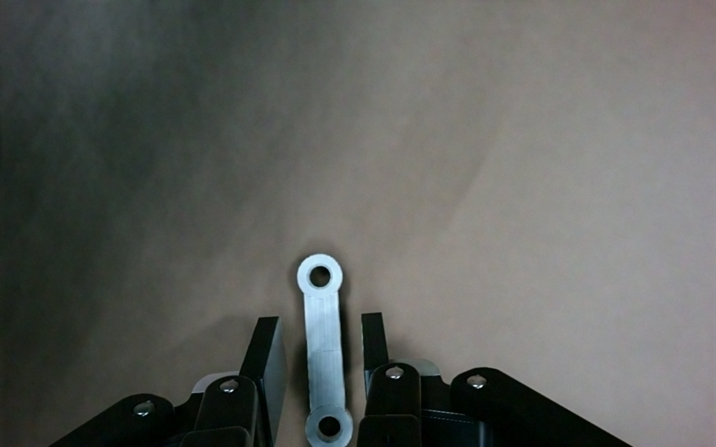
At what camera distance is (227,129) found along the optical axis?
0.630 feet

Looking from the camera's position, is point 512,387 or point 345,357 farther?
point 345,357

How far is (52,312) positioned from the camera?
18.2cm

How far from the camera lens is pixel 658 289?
18.5 cm

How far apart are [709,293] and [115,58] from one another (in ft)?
0.783

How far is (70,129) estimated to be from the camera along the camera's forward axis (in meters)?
0.191

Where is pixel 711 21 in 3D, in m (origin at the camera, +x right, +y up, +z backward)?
(0.139, 0.079, -0.199)

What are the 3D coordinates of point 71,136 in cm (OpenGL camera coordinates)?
(-10.8, 3.3, -19.1)

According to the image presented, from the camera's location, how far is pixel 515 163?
0.191m

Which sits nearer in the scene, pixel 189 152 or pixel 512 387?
pixel 512 387

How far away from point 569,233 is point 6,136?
213 millimetres

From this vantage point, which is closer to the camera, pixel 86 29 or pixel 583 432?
pixel 583 432

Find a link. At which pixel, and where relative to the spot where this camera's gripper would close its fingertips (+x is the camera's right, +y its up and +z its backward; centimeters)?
[326,403], offset (0.0, -2.1, -0.7)

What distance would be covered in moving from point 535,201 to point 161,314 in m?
0.143

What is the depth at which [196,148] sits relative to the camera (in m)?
0.191

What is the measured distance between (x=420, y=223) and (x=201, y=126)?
90mm

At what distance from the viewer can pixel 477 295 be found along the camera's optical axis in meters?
0.184

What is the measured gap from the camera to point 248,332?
18.2cm
